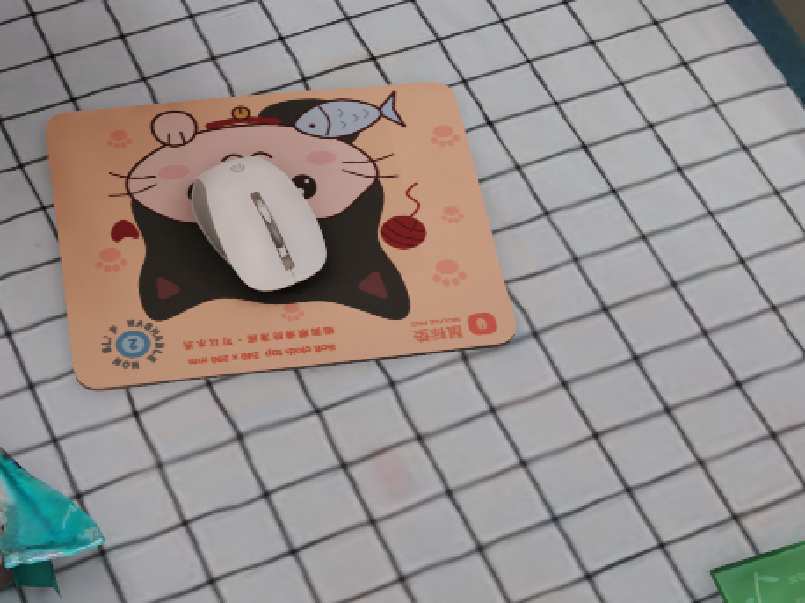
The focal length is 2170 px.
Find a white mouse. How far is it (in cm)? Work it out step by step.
Position in the image: (278, 243)
Opposite edges: (217, 251), (302, 194)
Apparent size = √((302 - 217)² + (251 - 194)²) = 102 px
True size ≈ 6.1 cm
Depth = focal length · true size / apparent size = 2170 · 6.1 / 102 = 129.8 cm
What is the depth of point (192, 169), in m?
1.33
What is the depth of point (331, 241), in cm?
130.5
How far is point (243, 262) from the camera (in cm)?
126.9
